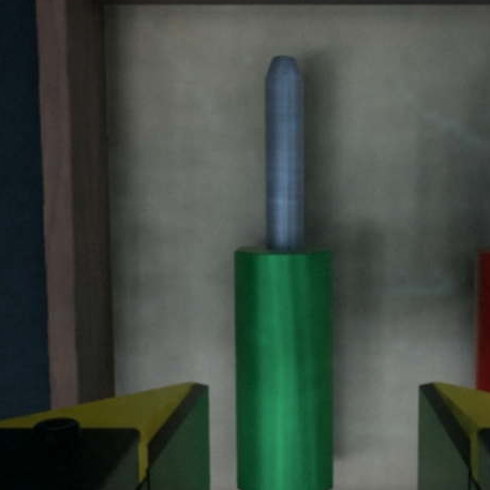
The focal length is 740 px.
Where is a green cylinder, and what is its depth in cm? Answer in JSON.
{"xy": [299, 463], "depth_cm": 13.2}
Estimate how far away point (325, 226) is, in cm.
14.6
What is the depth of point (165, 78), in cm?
14.3
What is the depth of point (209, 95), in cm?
14.3
